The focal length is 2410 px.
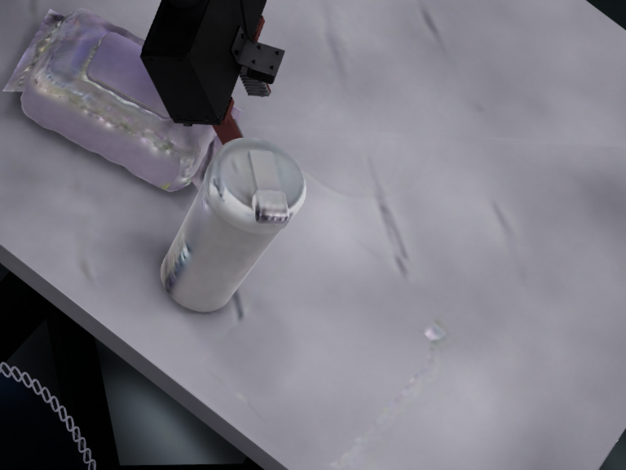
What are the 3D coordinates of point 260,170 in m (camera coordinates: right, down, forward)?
(-0.043, -0.052, 1.960)

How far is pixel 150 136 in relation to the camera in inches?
82.13

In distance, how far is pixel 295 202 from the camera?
1961mm

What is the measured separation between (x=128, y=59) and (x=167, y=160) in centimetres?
9.7

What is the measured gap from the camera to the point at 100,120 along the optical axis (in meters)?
2.085

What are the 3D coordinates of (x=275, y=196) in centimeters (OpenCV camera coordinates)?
(-3.0, -3.1, 194.0)

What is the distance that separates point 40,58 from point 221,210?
0.263 m

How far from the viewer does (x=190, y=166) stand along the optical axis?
2.097m

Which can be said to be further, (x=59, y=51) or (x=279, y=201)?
(x=59, y=51)

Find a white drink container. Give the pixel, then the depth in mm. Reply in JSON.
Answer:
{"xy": [204, 277], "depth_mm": 2022}

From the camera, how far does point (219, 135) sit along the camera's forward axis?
207.1 cm

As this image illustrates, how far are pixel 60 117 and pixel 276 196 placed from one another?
25.6 cm

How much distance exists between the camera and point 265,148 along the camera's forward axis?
78.02 inches

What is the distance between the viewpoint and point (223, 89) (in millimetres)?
2003

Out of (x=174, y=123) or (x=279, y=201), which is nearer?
(x=279, y=201)

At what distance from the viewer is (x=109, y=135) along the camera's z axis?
209.5cm

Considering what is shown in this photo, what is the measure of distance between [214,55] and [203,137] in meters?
0.139
